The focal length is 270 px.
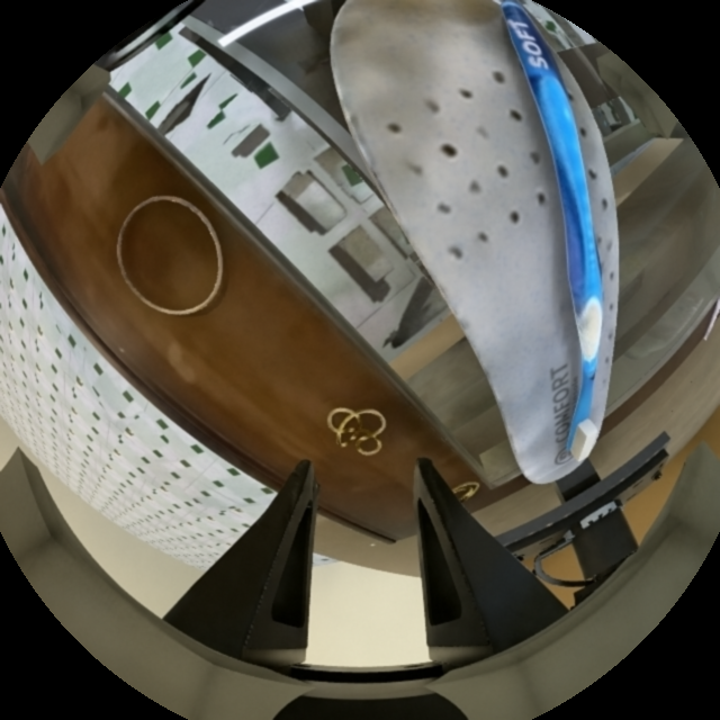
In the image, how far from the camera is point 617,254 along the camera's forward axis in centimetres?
6.2

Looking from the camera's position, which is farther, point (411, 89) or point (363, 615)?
point (363, 615)

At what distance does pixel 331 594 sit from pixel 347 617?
0.711ft

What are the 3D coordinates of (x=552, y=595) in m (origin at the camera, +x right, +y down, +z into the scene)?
(0.039, 0.048, 0.031)

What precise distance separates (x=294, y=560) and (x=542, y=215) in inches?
5.32

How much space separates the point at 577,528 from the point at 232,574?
0.282 m

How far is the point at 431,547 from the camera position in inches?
3.02

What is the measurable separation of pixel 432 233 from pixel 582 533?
285 millimetres

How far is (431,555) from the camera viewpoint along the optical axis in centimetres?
7.5

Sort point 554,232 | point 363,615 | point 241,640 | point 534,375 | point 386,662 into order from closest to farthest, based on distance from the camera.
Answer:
point 241,640
point 554,232
point 534,375
point 386,662
point 363,615

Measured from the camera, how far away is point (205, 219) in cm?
6.6

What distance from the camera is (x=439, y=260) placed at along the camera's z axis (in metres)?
0.071

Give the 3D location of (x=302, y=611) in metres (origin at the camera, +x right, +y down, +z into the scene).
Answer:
(-0.019, 0.084, 0.063)

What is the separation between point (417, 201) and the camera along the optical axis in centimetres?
6.2

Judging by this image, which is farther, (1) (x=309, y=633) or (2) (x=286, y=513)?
(1) (x=309, y=633)

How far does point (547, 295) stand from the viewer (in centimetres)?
7.4

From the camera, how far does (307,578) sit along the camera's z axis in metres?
0.071
